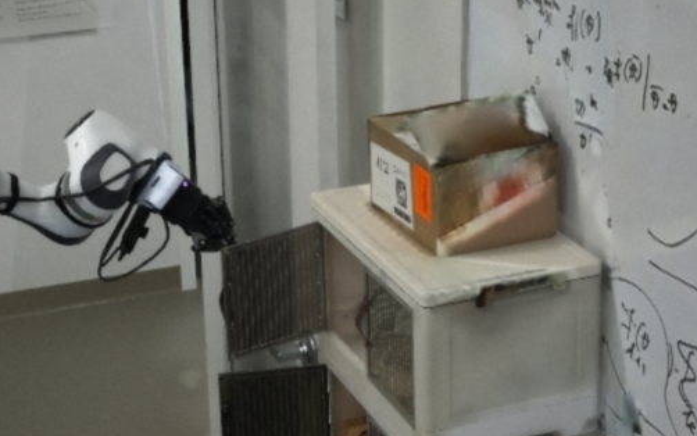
Now determine: the spot at (367, 86) or the cardboard box seen at (497, 145), which is farther from the camera?
A. the cardboard box seen at (497, 145)
B. the spot at (367, 86)
B.
How far from the spot at (637, 181) is the cardboard box seen at (497, 145)?
A. 0.24 meters
B. 0.47 meters
A.
Determine whether the spot at (415, 50) or the spot at (637, 181) is closer to the camera.
A. the spot at (415, 50)
B. the spot at (637, 181)
B.
Camera-to-spot at (454, 177) range?
A. 1.51 meters
B. 0.60 meters
C. 0.95 meters
D. 2.41 meters
D.
What is the distance between the camera and the spot at (497, 156)?
A. 3.64 meters
B. 2.43 meters
B.
